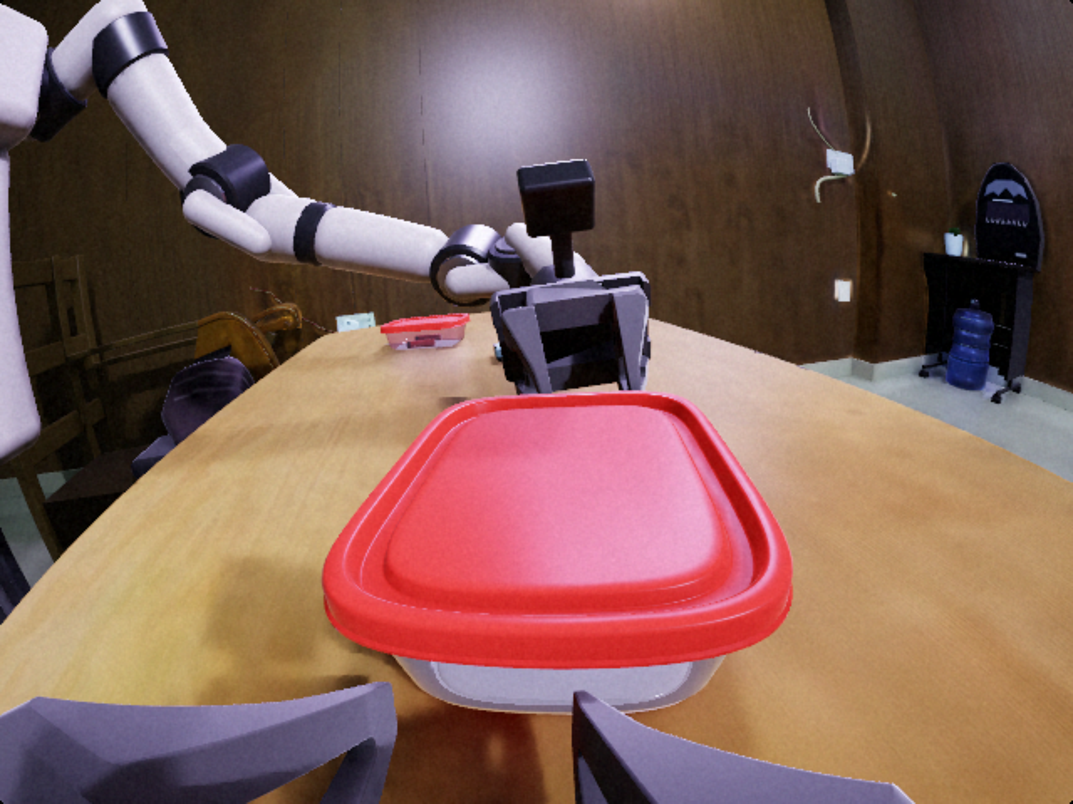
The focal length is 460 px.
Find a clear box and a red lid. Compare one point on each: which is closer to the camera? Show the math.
Clear box: at (446, 334), depth ~ 62.9 cm
Red lid: at (614, 531), depth ~ 11.3 cm
Depths: 11.3 < 62.9
Answer: red lid
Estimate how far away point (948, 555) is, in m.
0.135
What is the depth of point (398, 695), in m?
0.115
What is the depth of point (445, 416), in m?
0.200
